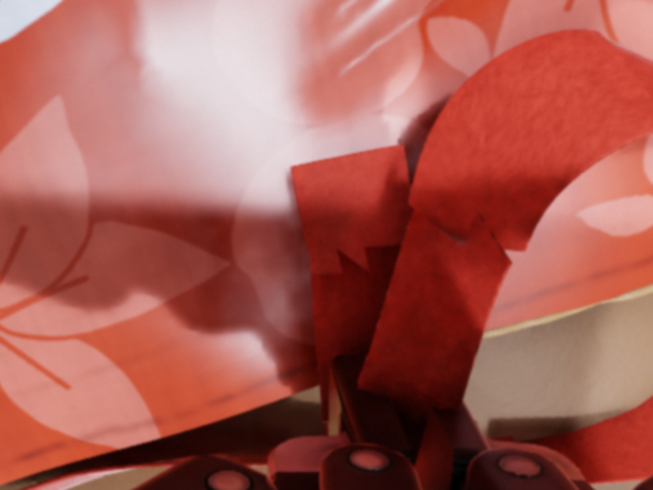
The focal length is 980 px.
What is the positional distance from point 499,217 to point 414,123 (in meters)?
0.032

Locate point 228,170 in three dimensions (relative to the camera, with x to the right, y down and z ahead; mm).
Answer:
(-16, -12, 156)

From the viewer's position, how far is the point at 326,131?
0.515 feet

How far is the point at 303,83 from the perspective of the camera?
0.153 metres

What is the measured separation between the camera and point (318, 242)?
158 mm

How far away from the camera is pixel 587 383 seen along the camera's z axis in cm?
20.9

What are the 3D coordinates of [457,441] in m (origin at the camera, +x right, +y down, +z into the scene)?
(0.018, 0.027, 0.137)

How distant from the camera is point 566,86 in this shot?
132 millimetres

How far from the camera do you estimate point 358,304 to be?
164 millimetres

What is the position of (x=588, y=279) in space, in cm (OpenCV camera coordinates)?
(4.5, 0.6, 17.9)

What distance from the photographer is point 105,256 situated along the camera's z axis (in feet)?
0.516

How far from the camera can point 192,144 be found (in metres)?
0.153

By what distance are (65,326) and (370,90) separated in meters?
0.063

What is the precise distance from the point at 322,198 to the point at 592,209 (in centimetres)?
4.8

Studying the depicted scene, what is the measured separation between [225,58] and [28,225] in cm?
4.1

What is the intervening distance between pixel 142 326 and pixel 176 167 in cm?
2.9

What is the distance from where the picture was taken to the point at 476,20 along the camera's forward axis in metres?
0.155

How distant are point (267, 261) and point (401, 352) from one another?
0.030m
